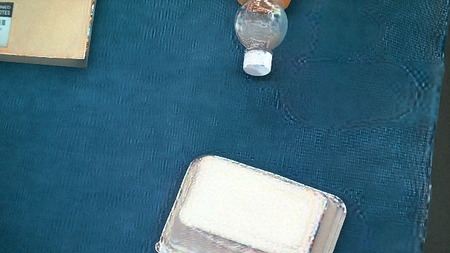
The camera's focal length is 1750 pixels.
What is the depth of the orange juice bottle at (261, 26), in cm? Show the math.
Physical size ≈ 5.8 cm
Endpoints: (234, 24), (287, 28)
Apparent size = √((287 − 234)² + (28 − 24)²) = 53 px
Distance = focal length × physical size ÷ apparent size = 1750 × 5.8 ÷ 53 = 191.5 cm
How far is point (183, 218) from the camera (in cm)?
178.8
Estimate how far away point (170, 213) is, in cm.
184.6
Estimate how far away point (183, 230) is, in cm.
179.4
